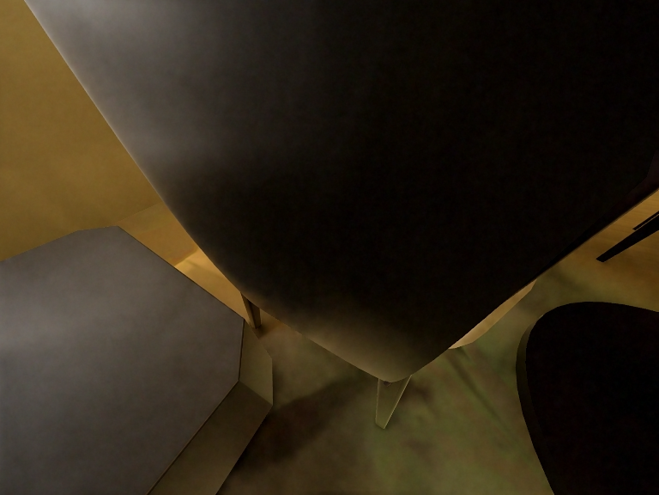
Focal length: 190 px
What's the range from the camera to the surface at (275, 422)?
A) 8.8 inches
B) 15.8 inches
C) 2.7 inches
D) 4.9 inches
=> B
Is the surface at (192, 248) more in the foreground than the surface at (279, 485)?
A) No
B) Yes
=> A
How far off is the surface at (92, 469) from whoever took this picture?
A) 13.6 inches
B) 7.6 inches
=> B
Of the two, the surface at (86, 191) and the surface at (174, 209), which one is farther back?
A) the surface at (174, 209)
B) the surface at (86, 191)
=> B
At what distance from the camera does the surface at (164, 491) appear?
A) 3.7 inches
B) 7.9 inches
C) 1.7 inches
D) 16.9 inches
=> B
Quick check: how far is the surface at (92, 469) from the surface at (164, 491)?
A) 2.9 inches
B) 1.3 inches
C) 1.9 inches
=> A
